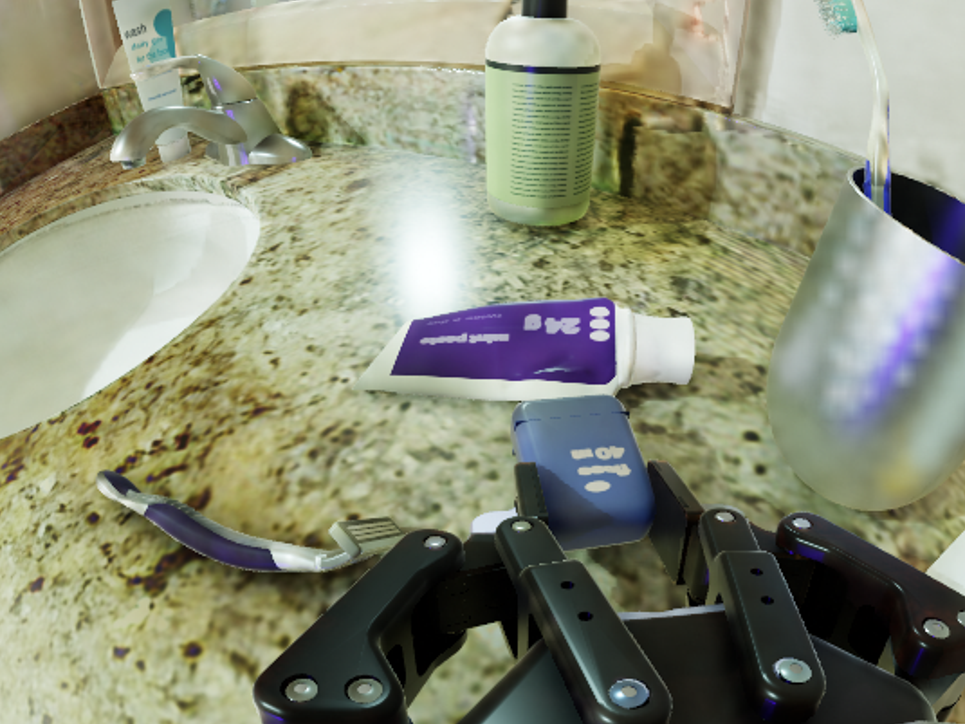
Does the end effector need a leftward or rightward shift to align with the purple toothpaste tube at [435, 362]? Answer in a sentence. The lateral correction needed for the purple toothpaste tube at [435, 362] is to the left.
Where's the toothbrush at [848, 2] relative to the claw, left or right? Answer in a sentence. To bring the tool in line with the toothbrush at [848, 2], nudge it right.
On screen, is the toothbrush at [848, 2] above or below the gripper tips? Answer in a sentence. In the photo, the toothbrush at [848, 2] is above the gripper tips.
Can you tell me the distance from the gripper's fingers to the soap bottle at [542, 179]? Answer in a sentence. The straight-line distance between the gripper tips and the soap bottle at [542, 179] is 210 mm.
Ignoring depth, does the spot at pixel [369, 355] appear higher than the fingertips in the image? Yes.
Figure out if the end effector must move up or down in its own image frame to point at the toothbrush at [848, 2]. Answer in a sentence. To point right at the toothbrush at [848, 2], the image-frame shift for the gripper is up.
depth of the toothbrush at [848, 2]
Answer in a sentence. The camera sees the toothbrush at [848, 2] at a depth of 117 mm.
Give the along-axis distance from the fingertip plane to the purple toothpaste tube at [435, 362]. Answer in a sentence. The approach depth from the fingertips to the purple toothpaste tube at [435, 362] is about 73 mm.
